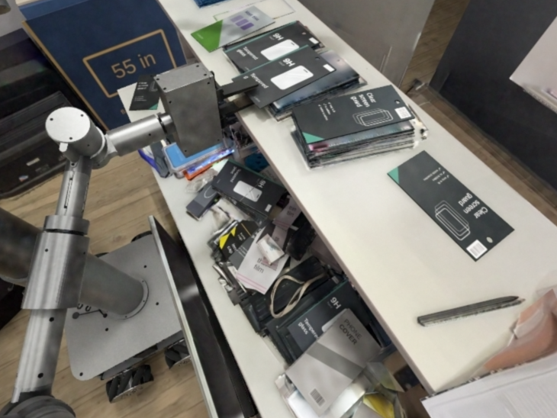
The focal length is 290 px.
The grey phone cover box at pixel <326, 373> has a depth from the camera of 0.59 m.
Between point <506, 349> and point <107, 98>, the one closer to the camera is point <506, 349>.
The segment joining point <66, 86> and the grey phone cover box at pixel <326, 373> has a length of 2.08 m.
